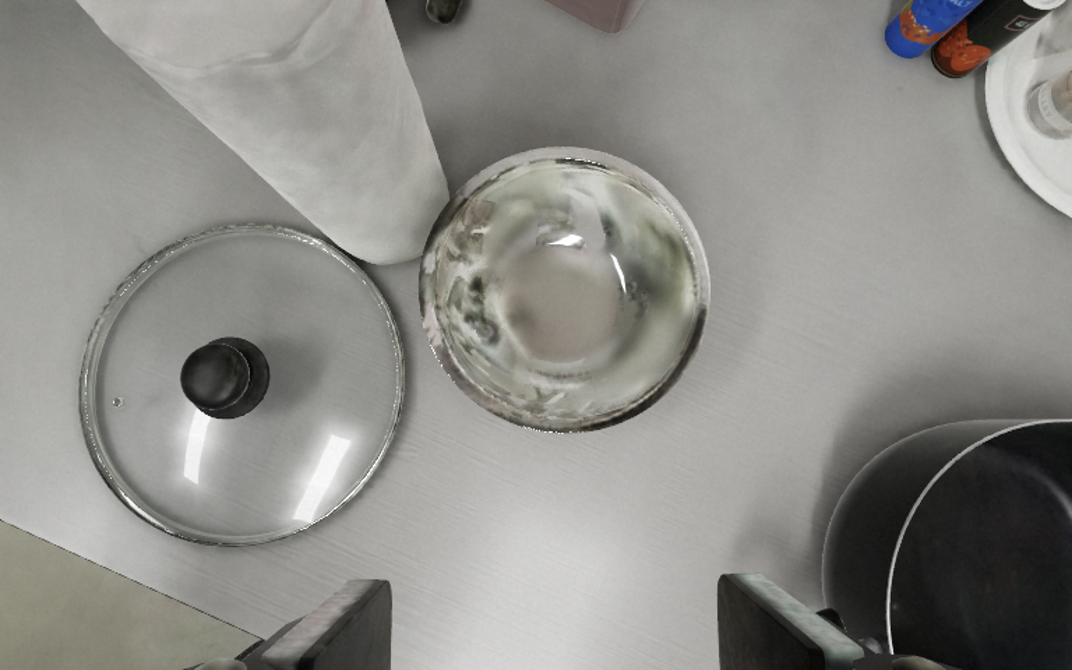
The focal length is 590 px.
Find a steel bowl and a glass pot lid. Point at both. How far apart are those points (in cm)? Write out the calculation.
Steel bowl: at (593, 339), depth ≈ 47.4 cm
Glass pot lid: at (299, 394), depth ≈ 43.5 cm
Gap across the image ≈ 22.3 cm
Depth gap = 47.4 - 43.5 = 3.9 cm
Straight-line distance = √(gap across the image² + depth gap²) = √(22.3² + 3.9²) = 22.6 cm
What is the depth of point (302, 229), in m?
0.481
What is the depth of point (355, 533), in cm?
45.1
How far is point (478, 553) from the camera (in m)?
0.451
